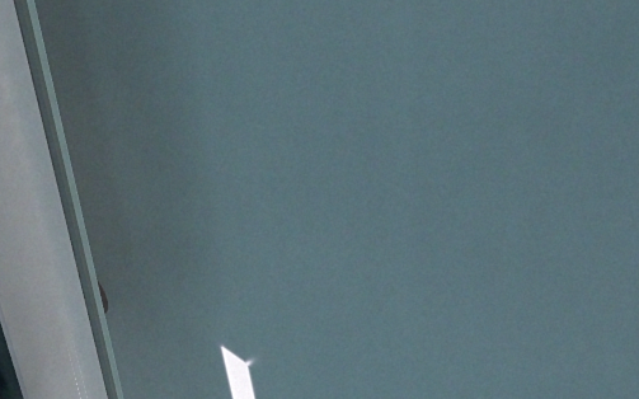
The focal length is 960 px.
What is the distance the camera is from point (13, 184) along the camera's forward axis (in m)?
0.194

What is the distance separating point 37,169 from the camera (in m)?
0.187

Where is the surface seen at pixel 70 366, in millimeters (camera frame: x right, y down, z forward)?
(-56, 37, 215)

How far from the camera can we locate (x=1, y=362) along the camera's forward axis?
0.250m

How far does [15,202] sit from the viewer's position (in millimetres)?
197

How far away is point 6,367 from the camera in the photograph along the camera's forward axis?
0.817 ft

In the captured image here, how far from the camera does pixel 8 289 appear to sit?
0.225 meters

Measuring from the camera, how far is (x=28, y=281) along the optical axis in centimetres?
21.2

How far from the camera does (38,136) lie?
0.605 ft

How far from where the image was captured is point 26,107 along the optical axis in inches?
7.10

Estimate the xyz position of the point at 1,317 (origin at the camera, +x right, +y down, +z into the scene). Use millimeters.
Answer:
(-79, 29, 237)

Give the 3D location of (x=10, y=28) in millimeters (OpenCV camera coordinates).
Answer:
(-55, -30, 173)
